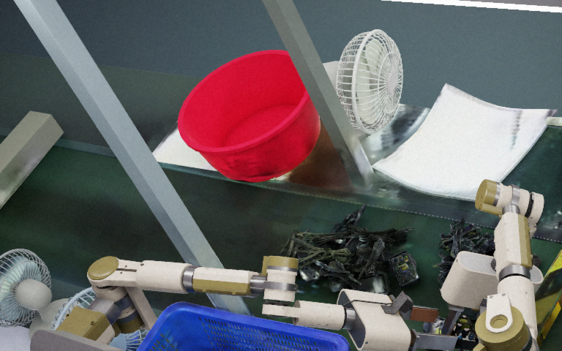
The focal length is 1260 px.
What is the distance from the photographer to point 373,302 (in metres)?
2.14

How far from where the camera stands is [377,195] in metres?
2.86

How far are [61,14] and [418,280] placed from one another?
0.96 meters

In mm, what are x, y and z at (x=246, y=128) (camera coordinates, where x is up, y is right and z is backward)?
(120, -87, -3193)

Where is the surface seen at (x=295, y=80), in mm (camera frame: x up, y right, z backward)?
(236, 36, -3125)

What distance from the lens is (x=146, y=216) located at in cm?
313.0

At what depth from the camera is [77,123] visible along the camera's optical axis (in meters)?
3.54

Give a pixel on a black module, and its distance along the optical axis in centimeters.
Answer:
(407, 266), 261.6 centimeters

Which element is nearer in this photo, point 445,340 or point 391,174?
point 445,340

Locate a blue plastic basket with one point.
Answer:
(184,314)

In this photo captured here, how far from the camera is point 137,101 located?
11.496 feet

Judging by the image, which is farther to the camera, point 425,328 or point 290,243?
point 290,243

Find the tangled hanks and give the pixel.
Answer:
[325, 253]

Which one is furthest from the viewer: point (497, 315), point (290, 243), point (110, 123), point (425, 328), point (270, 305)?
point (290, 243)

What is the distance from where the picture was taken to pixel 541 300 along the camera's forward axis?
95.71 inches

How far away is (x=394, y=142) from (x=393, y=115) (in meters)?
0.07

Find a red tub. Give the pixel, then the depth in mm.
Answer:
(243, 123), 3212 mm

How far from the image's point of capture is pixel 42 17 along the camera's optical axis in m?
2.08

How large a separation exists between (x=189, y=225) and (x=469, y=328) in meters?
0.59

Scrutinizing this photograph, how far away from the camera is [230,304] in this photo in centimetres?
257.5

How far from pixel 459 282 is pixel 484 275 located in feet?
0.14
